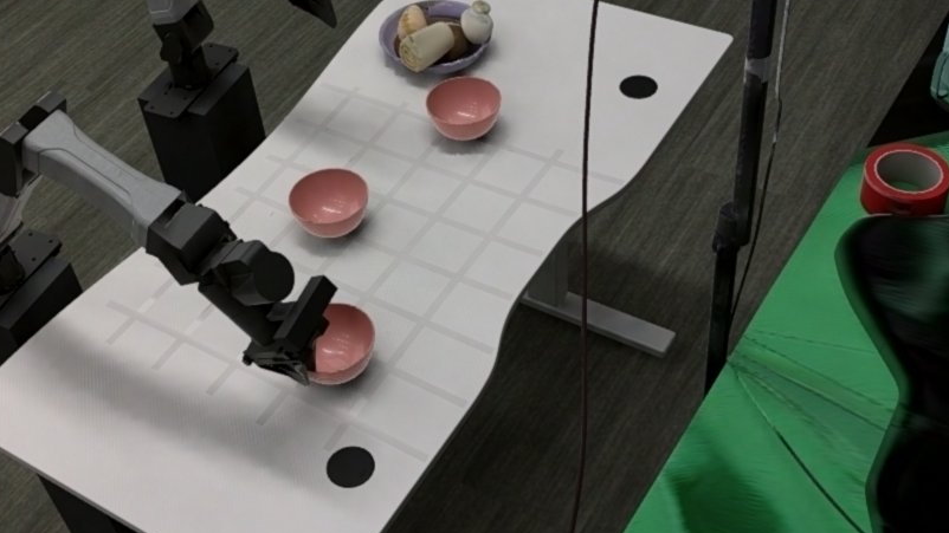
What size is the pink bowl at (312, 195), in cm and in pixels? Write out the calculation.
Actual span ≈ 11.9 cm
Edge pixels: (288, 202), (368, 202)
Apparent span = 368 - 288 = 80 px
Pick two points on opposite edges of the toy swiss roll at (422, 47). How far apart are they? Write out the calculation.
Actual span ≈ 9.2 cm
Edge pixels: (402, 60), (451, 31)
Apparent span = sqrt((451 - 402)^2 + (60 - 31)^2) = 57 px
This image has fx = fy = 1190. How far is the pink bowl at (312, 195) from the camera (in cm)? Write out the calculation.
Distance = focal length * actual span / apparent span = 1190 * 11.9 / 80 = 177.0 cm
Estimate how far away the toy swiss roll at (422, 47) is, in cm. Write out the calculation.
Distance = focal length * actual span / apparent span = 1190 * 9.2 / 57 = 192.1 cm
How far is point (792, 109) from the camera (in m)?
2.86
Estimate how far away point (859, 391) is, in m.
1.31
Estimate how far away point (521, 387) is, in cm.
237.2
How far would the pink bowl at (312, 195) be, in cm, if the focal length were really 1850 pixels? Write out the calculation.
Distance = focal length * actual span / apparent span = 1850 * 11.9 / 80 = 275.2 cm
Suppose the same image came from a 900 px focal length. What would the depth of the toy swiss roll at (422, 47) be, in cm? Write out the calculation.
Distance = focal length * actual span / apparent span = 900 * 9.2 / 57 = 145.3 cm
